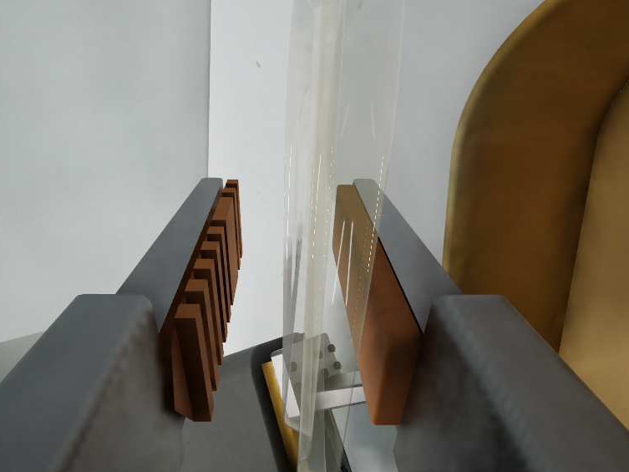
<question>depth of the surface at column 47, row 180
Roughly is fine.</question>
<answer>About 41 cm</answer>
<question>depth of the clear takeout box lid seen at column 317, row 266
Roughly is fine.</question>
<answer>About 4 cm</answer>
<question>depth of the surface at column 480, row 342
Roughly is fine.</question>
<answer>About 3 cm</answer>
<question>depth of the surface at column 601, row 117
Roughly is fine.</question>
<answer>About 9 cm</answer>
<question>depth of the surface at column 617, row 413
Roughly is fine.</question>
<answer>About 10 cm</answer>
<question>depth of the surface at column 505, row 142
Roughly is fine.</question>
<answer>About 8 cm</answer>
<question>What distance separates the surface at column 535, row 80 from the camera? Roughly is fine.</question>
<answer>About 7 cm</answer>
